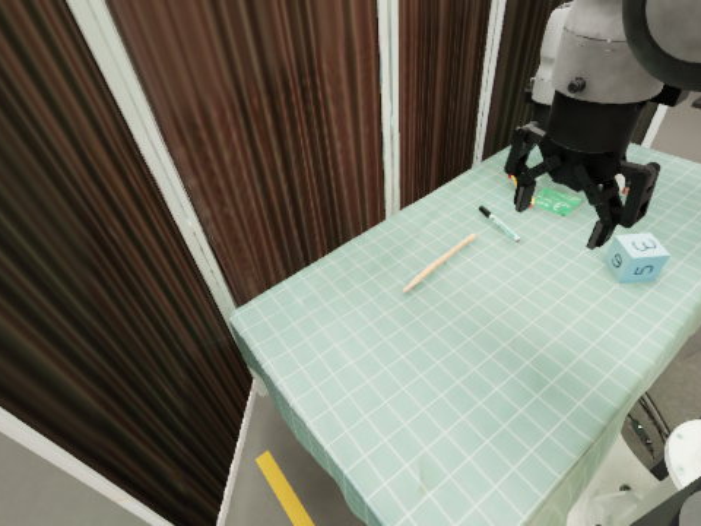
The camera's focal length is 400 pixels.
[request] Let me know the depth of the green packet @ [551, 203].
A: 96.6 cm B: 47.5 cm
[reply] A
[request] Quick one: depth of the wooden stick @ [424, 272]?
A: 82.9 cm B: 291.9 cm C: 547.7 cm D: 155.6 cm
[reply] A
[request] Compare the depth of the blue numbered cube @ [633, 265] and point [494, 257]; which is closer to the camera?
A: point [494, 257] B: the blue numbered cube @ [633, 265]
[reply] B
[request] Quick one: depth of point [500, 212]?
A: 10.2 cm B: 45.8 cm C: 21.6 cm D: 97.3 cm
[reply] D
